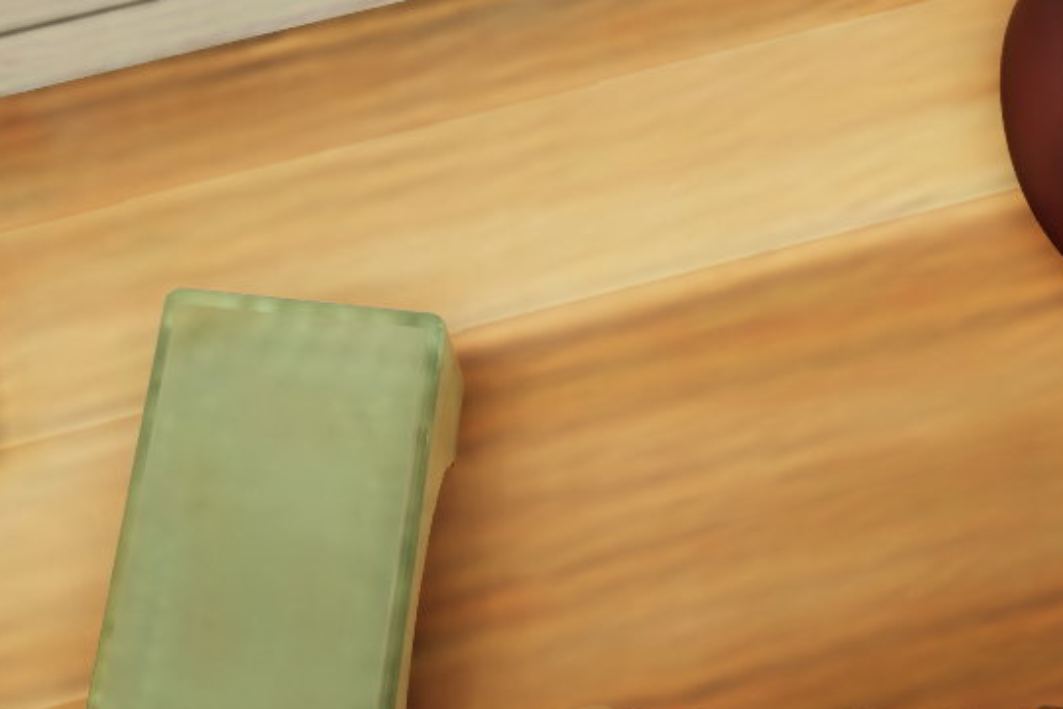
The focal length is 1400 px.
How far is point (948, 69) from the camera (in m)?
0.183
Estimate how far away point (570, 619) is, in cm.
16.4
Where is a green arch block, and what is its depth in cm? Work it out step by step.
Location: (336, 488)
Edges: (120, 526), (420, 581)
Size in the image = √((420 - 120)² + (581 - 526)²) = 305 px
Real size ≈ 3.0 cm
Depth = focal length × real size / size in the image = 1400 × 3.0 / 305 = 13.8 cm
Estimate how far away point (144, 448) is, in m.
0.141
